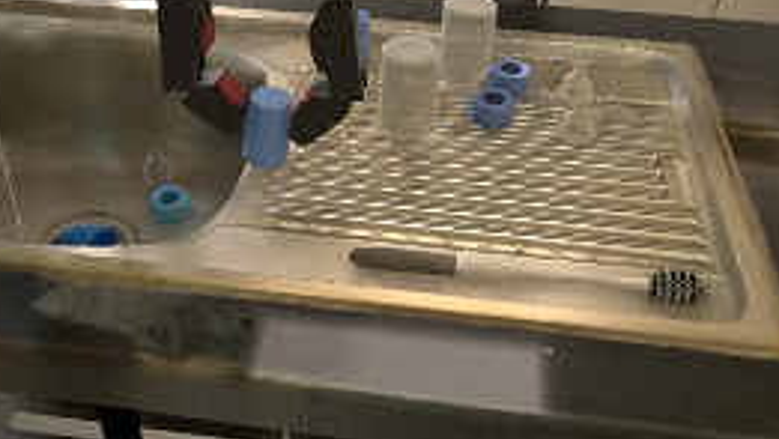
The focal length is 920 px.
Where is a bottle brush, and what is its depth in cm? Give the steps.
Position in the image: (670, 294)
Opposite edges: (349, 255), (709, 291)
Apparent span = √((709 − 349)² + (291 − 255)²) = 362 px
Physical span ≈ 28.7 cm
Distance from the camera = focal length × physical span ÷ apparent span = 920 × 28.7 ÷ 362 = 72.9 cm
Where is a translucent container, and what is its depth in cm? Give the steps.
Position in the image: (413, 88)
Opposite edges: (408, 36), (408, 149)
Apparent span = 149 − 36 = 113 px
Physical span ≈ 11.1 cm
Distance from the camera = focal length × physical span ÷ apparent span = 920 × 11.1 ÷ 113 = 90.4 cm
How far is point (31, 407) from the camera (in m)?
1.625
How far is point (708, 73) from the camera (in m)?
0.995
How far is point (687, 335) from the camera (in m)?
0.688
